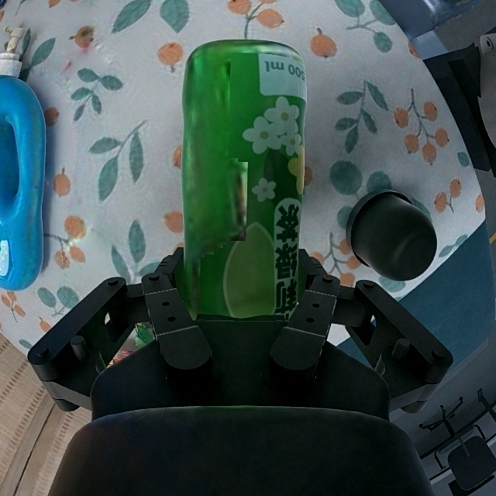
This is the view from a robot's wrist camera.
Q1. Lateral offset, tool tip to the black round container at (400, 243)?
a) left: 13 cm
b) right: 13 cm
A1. b)

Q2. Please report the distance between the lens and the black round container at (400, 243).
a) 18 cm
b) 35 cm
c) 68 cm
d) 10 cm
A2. a)

